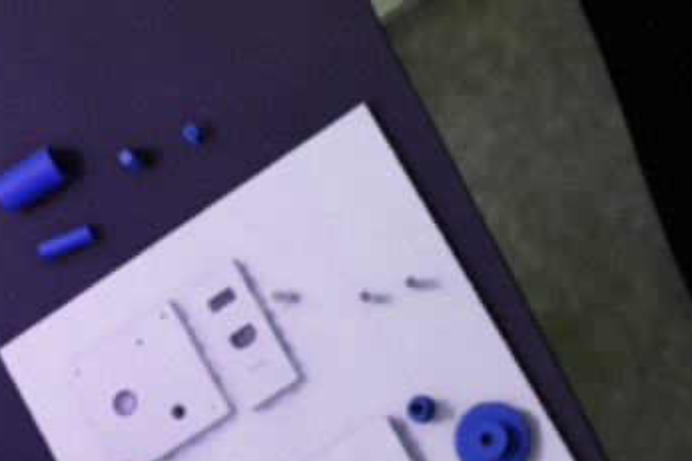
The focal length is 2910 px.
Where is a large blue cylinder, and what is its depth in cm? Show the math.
Position in the image: (36, 172)
Edge pixels: (20, 162), (41, 195)
Size in pixels = sqrt((41 - 20)^2 + (195 - 162)^2) = 39 px
Actual size: about 3.3 cm
Depth = focal length * actual size / size in pixels = 2910 * 3.3 / 39 = 246.2 cm
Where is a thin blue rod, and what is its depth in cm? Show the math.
Position in the image: (88, 236)
Edge pixels: (39, 252), (95, 229)
Size in pixels = sqrt((95 - 39)^2 + (252 - 229)^2) = 61 px
Actual size: about 5.2 cm
Depth = focal length * actual size / size in pixels = 2910 * 5.2 / 61 = 248.1 cm
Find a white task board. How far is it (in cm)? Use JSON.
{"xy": [178, 430], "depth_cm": 240.9}
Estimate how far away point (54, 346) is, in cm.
246.5
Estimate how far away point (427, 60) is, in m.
3.211
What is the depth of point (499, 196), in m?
3.171
